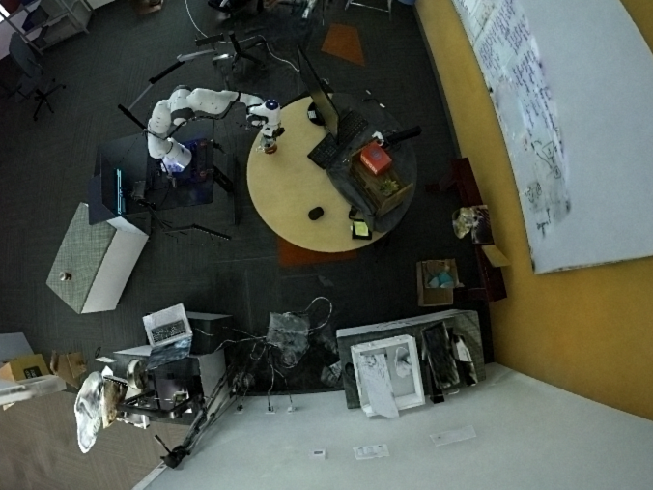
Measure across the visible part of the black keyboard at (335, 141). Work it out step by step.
Physical size: about 43.8 cm
Edge pixels: (314, 163), (362, 115)
Size in the image = sqrt((362 - 314)^2 + (163 - 115)^2) = 68 px
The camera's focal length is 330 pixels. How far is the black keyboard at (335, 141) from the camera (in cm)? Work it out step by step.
Depth = focal length * physical size / size in the image = 330 * 43.8 / 68 = 212.6 cm
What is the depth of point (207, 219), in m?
2.682
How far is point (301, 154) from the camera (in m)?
2.039
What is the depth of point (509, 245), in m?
2.041
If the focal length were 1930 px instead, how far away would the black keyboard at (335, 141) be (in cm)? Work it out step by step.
Depth = focal length * physical size / size in the image = 1930 * 43.8 / 68 = 1243.1 cm
